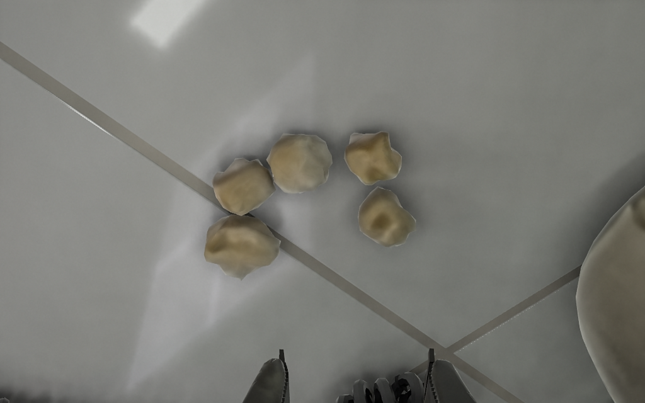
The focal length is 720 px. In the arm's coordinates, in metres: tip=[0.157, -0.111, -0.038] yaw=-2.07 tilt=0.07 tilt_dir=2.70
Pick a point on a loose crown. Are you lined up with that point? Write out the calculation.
Loose crown: pixel (388, 216)
Going straight down, the gripper lands at: (347, 224)
Offset right in the image ≈ 0.009 m
Offset up in the image ≈ 0.011 m
Image right, in the arm's axes = (cos(yaw), sin(yaw)) = (cos(-2.07), sin(-2.07)) = (-0.479, -0.878)
Image up, in the arm's axes = (-sin(yaw), cos(yaw)) = (0.878, -0.479)
Move = offset right × image right + offset up × image up = 0.009 × (-0.479, -0.878) + 0.011 × (0.878, -0.479) = (0.005, -0.013) m
Target = tip + move = (0.157, -0.111) + (0.005, -0.013) = (0.162, -0.124) m
Length of the move = √(0.005² + (-0.013)²) = 0.014 m
Lined up (within 0.02 m)? 0.014 < 0.02, so yes
